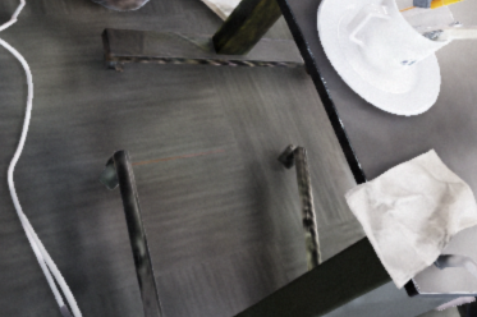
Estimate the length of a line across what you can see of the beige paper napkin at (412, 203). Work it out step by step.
Physical size ≈ 10.0 cm
Edge pixels: (392, 168), (441, 251)
Size in the image = √((441 − 392)² + (251 − 168)²) = 96 px
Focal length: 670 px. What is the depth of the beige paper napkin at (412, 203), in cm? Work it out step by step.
Depth = focal length × physical size ÷ size in the image = 670 × 10.0 ÷ 96 = 69.8 cm
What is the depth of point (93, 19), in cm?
151.4
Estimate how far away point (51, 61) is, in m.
1.398
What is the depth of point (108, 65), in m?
1.440
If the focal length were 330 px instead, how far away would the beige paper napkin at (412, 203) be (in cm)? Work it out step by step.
Depth = focal length × physical size ÷ size in the image = 330 × 10.0 ÷ 96 = 34.4 cm
